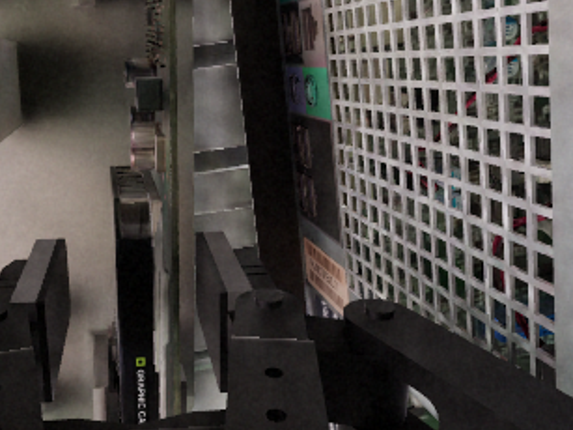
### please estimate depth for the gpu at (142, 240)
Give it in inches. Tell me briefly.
Maybe 6 inches.

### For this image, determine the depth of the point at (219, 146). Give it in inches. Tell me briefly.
It's roughly 9 inches from the lens.

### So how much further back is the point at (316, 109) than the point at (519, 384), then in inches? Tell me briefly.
Approximately 4 inches.

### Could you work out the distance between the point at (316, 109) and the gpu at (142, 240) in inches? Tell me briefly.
~3 inches

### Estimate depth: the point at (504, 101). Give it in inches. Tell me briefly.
Maybe 4 inches.

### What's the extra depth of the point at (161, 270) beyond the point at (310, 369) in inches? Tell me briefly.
It's 3 inches deeper.

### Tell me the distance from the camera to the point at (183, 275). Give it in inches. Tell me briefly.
About 9 inches.

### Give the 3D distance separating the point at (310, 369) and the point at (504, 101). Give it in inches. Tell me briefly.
2 inches

